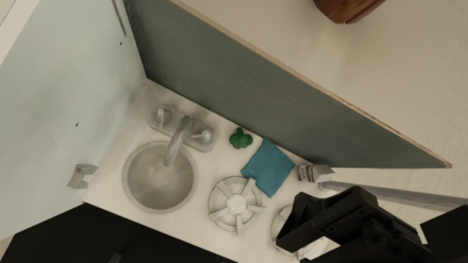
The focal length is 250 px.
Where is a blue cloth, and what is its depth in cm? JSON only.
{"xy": [273, 173], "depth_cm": 59.7}
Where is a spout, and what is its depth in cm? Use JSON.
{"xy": [183, 129], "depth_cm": 39.8}
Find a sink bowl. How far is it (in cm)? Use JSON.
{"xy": [154, 186], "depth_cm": 59.1}
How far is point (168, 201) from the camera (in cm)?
57.5
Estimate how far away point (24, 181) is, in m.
0.267
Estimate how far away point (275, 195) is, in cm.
60.5
